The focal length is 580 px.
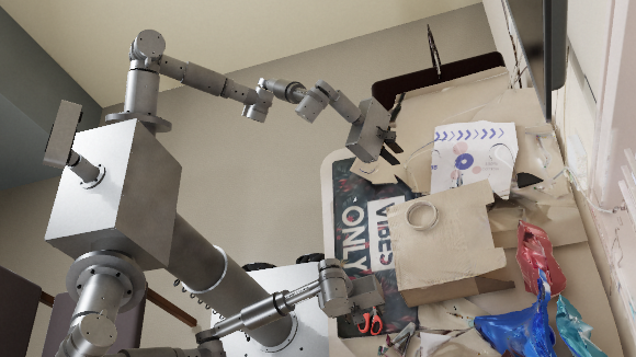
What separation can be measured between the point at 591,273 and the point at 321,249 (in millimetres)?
1336

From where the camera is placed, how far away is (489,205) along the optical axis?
64.55 inches

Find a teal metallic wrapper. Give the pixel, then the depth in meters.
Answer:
[587, 349], 1.161 meters

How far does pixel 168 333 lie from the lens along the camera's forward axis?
264.2 cm

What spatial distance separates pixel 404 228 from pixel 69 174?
852mm

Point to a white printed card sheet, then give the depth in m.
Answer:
(480, 137), 1.724 m

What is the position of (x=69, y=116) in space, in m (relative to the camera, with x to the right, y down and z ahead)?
(-0.508, -0.127, 1.175)

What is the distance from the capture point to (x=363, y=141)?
1.435 meters

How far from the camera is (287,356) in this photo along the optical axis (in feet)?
6.842

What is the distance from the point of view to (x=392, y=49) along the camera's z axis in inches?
123.16

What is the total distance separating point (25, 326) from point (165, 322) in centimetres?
65.3

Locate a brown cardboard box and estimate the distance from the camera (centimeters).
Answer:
(419, 269), 147.6 centimeters

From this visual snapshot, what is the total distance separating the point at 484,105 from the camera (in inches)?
71.58

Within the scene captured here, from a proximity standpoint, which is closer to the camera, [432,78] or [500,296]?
[500,296]

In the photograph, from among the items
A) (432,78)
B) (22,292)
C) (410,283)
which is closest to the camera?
(410,283)

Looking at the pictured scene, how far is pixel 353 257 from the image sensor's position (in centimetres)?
170.1

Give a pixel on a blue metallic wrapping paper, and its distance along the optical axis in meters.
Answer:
(533, 330), 1.325 meters

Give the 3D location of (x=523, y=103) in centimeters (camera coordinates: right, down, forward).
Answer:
(61.8, -22.6, 174.0)

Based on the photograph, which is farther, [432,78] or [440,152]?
[432,78]

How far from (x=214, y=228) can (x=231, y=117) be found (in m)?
0.703

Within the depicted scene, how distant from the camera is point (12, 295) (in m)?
2.139
